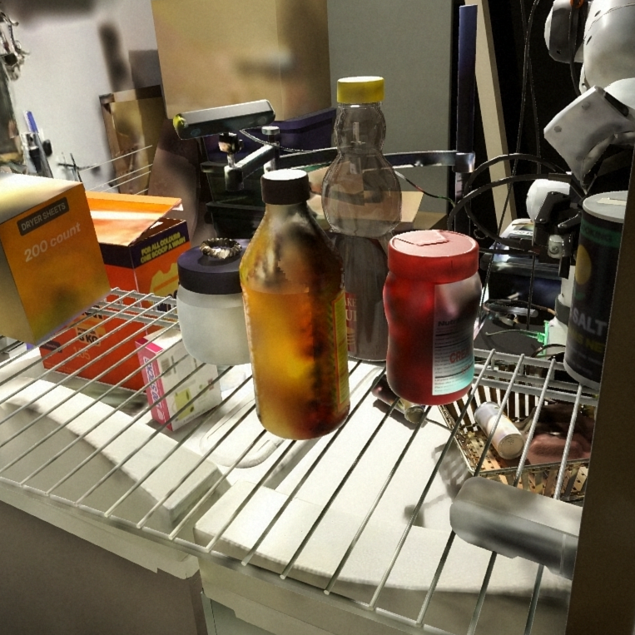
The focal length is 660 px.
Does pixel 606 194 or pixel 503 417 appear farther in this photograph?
pixel 503 417

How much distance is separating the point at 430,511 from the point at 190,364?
427 millimetres

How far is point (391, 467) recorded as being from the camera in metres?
0.932

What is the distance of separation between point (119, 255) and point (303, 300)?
0.704 m

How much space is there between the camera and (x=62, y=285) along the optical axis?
0.642 meters

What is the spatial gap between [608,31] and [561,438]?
0.538m

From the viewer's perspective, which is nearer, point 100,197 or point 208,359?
point 208,359

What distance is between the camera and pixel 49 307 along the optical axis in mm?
633

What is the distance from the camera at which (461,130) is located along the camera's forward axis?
1.481 metres

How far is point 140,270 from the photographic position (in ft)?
3.443

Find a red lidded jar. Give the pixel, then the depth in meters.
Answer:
(424, 319), 0.449 meters

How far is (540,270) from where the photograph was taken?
1.516 m

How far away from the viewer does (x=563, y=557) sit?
34.0cm

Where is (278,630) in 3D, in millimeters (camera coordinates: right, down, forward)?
(-43, 347, 729)

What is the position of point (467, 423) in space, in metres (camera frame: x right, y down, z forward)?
(0.226, 0.159, 0.991)

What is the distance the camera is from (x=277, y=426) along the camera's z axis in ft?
1.493

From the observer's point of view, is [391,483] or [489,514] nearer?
[489,514]

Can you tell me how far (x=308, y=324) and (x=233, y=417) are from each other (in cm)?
66.2
